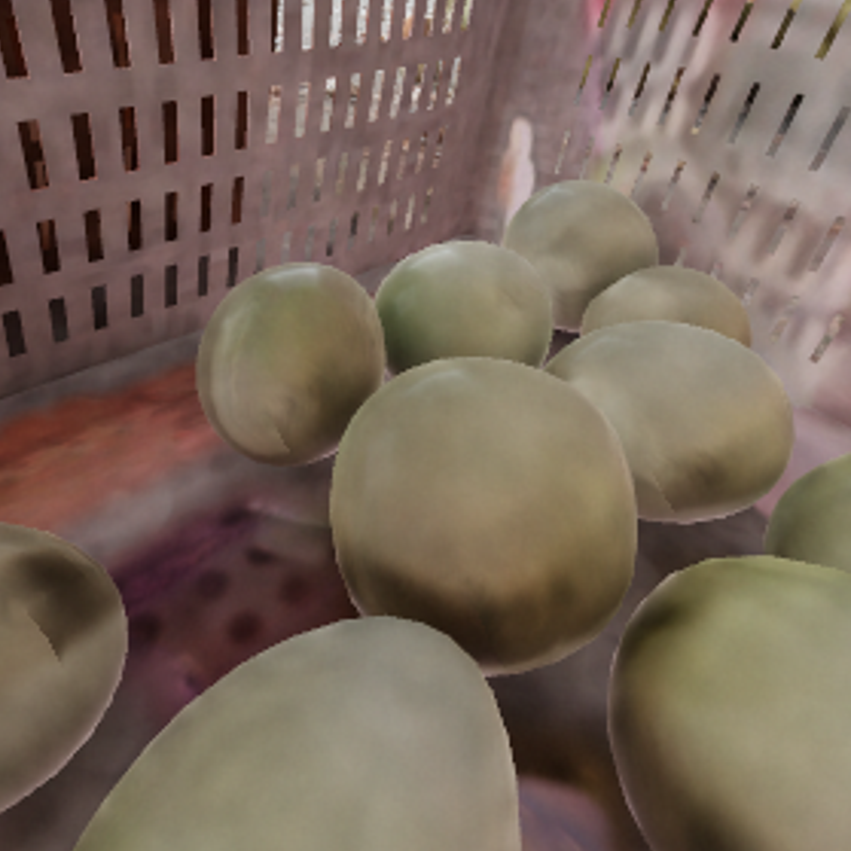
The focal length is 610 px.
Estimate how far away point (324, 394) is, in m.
0.193
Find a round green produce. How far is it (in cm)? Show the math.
Pixel: (266, 352)
Edge pixels: (229, 448), (347, 275)
Apparent span = sqrt((347 - 229)^2 + (448 - 275)^2) = 209 px
Real span: about 7.2 cm
Distance from the camera = focal length * real span / apparent span = 610 * 7.2 / 209 = 21.0 cm
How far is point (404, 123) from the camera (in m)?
0.332
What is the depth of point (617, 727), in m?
0.135
